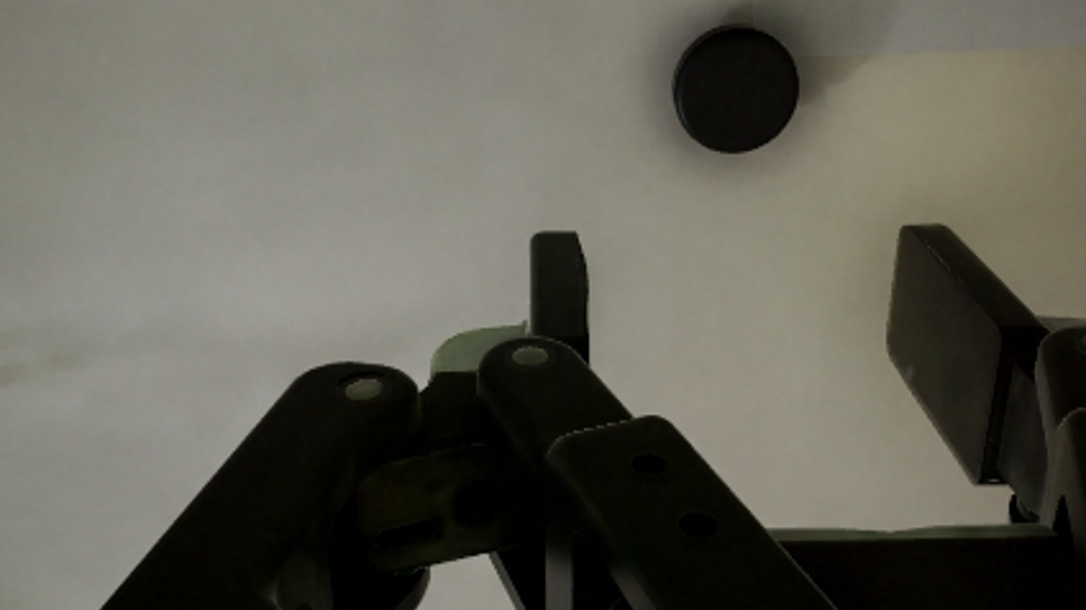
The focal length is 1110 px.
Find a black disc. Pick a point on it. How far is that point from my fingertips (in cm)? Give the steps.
Where the fingertips would meet: at (732, 279), depth ≈ 17.1 cm
Black disc: at (728, 73), depth ≈ 18.7 cm
Forward = object depth - fingertip depth = 18.7 - 17.1 = 1.6 cm
Right of the fingertips ≈ 0.3 cm
Down from the fingertips ≈ -3.5 cm
Total distance = √(forward² + right² + down²) = √(1.6² + 0.3² + (-3.5)²) = 3.9 cm
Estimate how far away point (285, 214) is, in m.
0.207
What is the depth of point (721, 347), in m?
0.218
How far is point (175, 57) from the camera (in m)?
0.195
